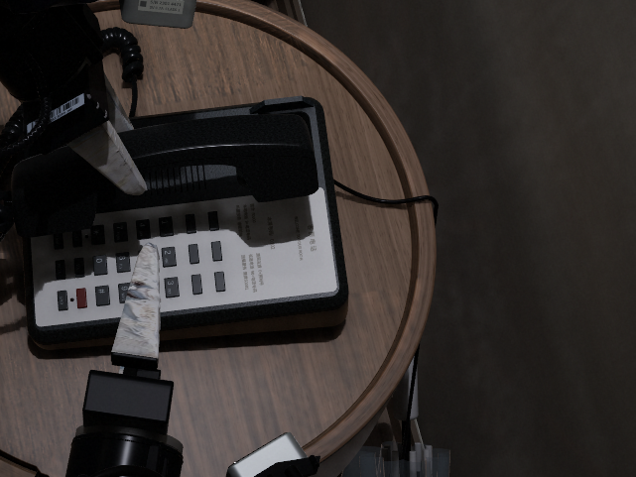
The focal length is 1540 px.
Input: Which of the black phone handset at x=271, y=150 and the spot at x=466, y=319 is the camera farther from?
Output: the spot at x=466, y=319
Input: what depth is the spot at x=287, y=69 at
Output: approx. 114.8 centimeters
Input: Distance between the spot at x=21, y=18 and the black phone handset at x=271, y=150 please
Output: approx. 18.4 centimeters
